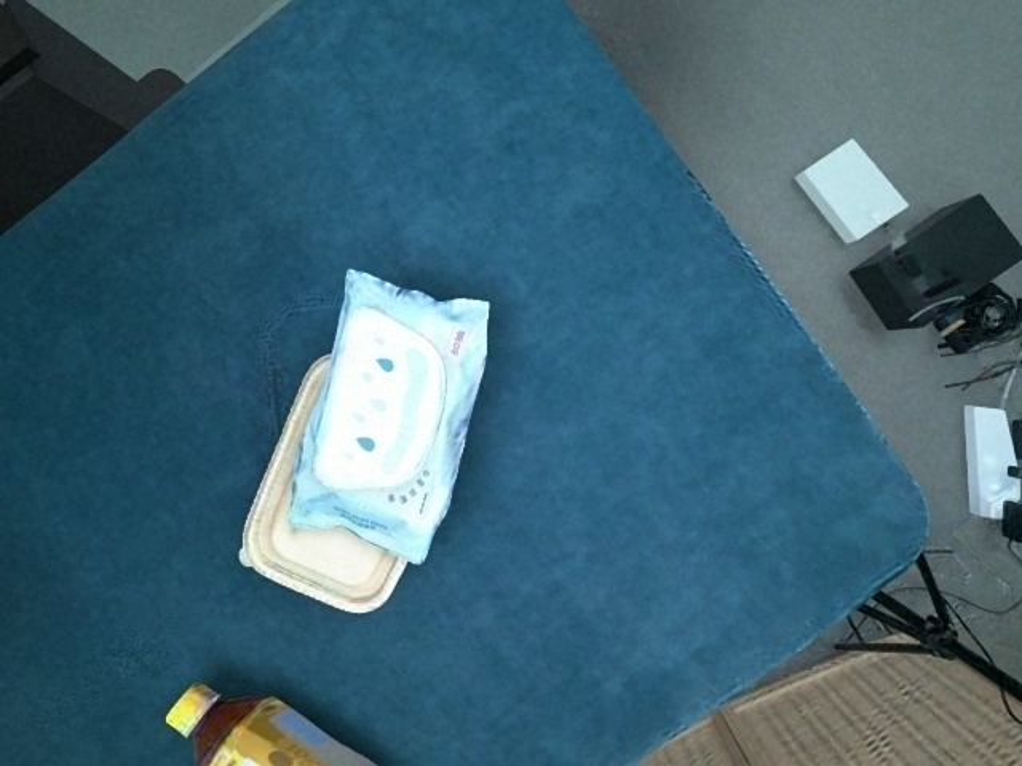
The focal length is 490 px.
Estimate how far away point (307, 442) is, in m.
0.353
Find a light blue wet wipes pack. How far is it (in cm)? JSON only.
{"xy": [382, 356], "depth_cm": 33.8}
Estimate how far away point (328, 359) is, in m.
0.371
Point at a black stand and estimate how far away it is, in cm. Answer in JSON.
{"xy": [934, 632], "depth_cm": 74.6}
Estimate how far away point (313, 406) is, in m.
0.377
